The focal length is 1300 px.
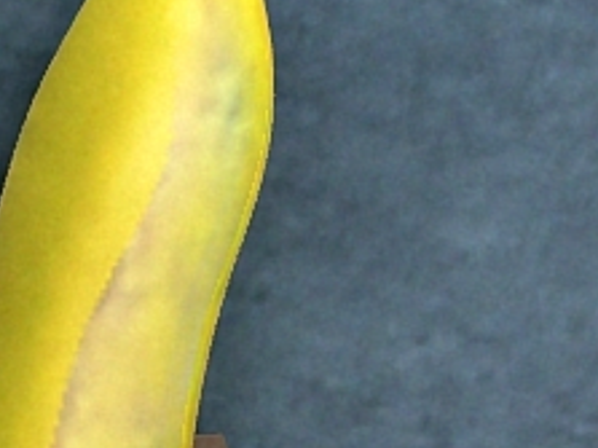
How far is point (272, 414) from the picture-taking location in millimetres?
218

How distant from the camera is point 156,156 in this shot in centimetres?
16.2

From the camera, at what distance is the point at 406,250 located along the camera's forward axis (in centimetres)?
21.7

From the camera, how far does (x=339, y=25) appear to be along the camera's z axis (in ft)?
0.69

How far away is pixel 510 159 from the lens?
21.7 cm

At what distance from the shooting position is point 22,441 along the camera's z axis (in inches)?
6.61

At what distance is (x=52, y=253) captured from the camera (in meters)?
0.17

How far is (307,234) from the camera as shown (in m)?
0.21

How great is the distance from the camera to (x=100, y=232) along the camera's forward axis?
0.535ft
